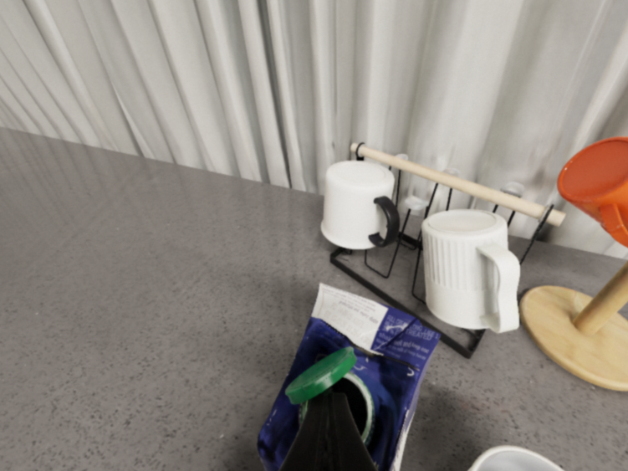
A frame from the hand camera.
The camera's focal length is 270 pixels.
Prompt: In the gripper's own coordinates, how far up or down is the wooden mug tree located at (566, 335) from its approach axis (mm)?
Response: Down by 88 mm

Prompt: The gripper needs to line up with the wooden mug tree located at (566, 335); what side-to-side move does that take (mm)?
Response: Right by 282 mm

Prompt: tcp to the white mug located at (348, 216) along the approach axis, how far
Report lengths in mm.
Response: Approximately 227 mm

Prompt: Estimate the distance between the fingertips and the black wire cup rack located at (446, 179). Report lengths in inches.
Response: Approximately 10 in

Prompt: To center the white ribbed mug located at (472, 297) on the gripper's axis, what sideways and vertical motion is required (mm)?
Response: Right by 131 mm, then down by 15 mm

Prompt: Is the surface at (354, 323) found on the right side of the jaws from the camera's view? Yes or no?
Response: Yes

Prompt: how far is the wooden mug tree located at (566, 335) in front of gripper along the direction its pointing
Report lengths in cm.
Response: Approximately 21 cm

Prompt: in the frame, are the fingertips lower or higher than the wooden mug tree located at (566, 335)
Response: Lower

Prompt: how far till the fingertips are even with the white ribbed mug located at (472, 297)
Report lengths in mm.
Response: Approximately 147 mm

